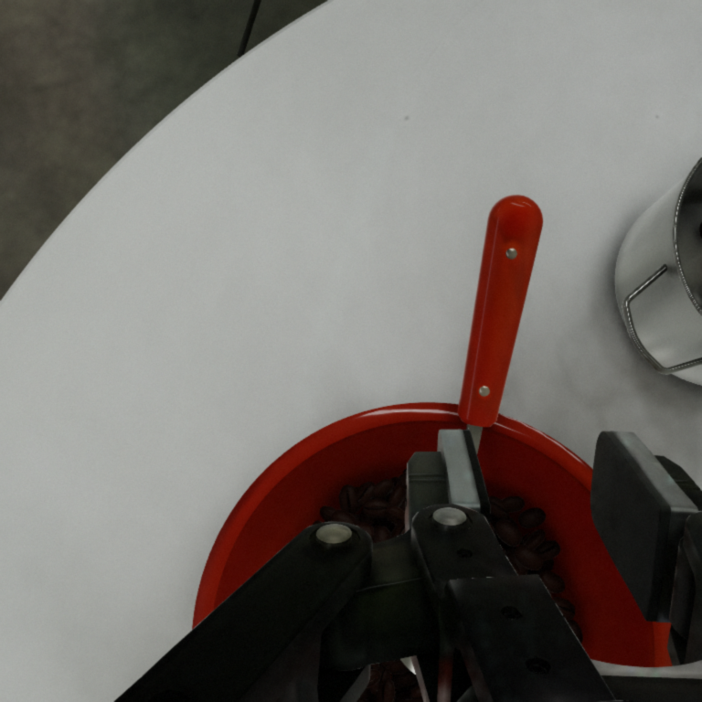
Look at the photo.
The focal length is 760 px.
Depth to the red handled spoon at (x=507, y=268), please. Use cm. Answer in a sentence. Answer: I'd say 24.8 cm.
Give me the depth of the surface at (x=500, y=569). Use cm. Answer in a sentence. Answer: I'd say 10.7 cm.
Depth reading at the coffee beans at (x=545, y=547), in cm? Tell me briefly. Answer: Close to 29.0 cm.
